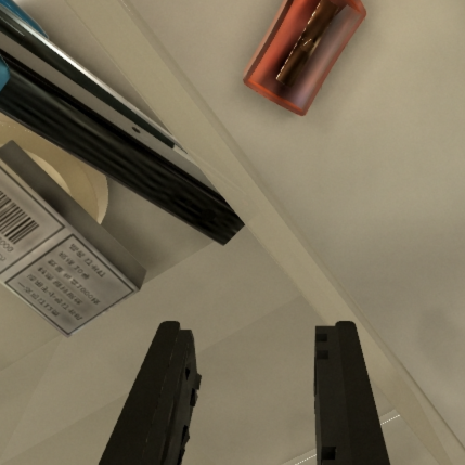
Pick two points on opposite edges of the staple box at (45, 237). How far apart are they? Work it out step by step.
Physical span ≈ 3.1 cm
Edge pixels: (1, 283), (79, 203)
Apparent span = √((79 - 1)² + (283 - 203)²) = 112 px
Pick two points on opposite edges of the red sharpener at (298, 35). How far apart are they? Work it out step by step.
Physical span ≈ 1.9 cm
Edge pixels: (273, 21), (337, 58)
Apparent span = √((337 - 273)² + (58 - 21)²) = 74 px
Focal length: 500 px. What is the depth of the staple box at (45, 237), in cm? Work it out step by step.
Depth = focal length · physical span / apparent span = 500 · 3.1 / 112 = 13.8 cm
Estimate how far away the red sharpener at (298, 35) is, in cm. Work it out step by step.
Depth = focal length · physical span / apparent span = 500 · 1.9 / 74 = 12.8 cm
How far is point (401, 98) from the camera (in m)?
0.148
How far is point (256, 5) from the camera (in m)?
0.134
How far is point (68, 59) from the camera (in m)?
0.130
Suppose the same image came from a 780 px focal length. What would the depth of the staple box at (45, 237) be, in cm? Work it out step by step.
Depth = focal length · physical span / apparent span = 780 · 3.1 / 112 = 21.6 cm
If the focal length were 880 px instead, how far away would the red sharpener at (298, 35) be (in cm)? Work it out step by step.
Depth = focal length · physical span / apparent span = 880 · 1.9 / 74 = 22.6 cm
